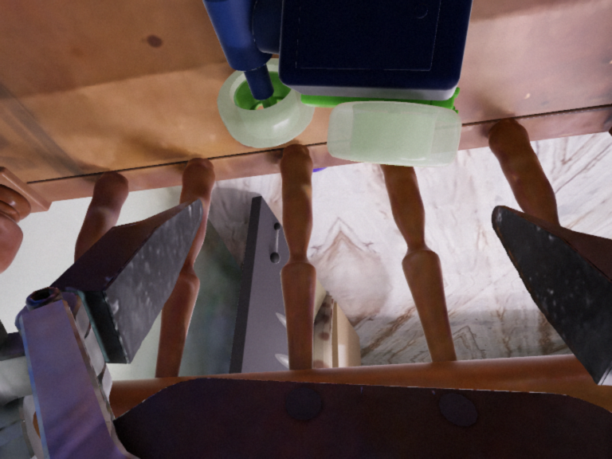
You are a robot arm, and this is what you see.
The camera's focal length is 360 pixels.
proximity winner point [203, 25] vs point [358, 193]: point [203, 25]
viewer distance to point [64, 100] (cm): 31.8
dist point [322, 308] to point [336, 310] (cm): 22.8
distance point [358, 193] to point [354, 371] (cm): 85.6
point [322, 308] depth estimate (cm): 147.4
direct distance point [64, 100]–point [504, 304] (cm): 187.2
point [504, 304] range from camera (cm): 172.0
